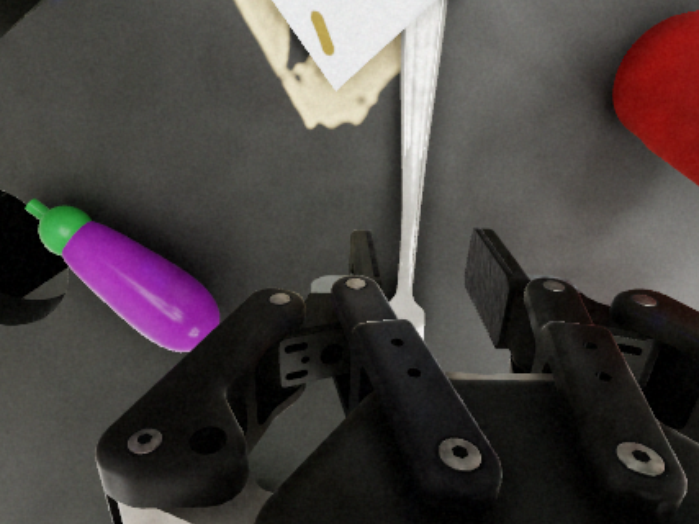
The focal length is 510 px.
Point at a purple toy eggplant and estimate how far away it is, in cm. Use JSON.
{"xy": [151, 290], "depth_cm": 20.5}
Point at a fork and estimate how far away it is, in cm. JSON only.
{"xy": [413, 144], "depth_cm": 19.6}
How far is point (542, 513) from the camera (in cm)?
7.1
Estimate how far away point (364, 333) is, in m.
0.099
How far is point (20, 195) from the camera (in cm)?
21.9
